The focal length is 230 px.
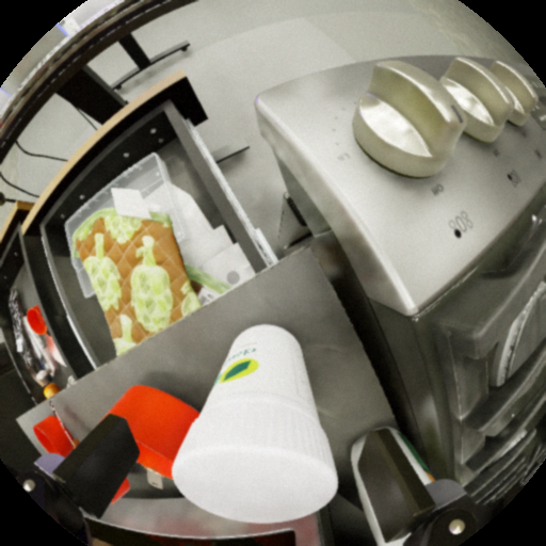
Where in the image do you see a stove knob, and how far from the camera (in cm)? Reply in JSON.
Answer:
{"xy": [405, 99], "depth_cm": 5.8}

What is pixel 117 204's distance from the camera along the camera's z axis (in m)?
0.196

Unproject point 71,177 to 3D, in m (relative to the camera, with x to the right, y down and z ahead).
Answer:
(-0.273, -0.130, 0.203)

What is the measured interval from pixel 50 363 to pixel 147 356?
1.330ft

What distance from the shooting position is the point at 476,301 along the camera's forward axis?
62 mm

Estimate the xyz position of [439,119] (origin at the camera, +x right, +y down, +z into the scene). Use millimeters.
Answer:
(57, -53, 51)

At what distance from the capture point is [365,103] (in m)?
0.072

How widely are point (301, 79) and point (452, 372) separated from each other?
17.1 centimetres

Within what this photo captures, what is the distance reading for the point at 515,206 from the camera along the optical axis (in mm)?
69

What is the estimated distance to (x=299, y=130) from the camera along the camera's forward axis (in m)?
0.093

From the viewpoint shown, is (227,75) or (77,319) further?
(227,75)

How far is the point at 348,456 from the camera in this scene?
0.542 feet

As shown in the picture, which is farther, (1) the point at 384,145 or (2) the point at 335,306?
(2) the point at 335,306

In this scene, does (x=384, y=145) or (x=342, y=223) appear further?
(x=342, y=223)

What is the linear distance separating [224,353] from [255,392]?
0.093m

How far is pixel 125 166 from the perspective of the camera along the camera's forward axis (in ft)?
0.837

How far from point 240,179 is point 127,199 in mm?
854

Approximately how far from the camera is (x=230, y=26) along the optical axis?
868 mm
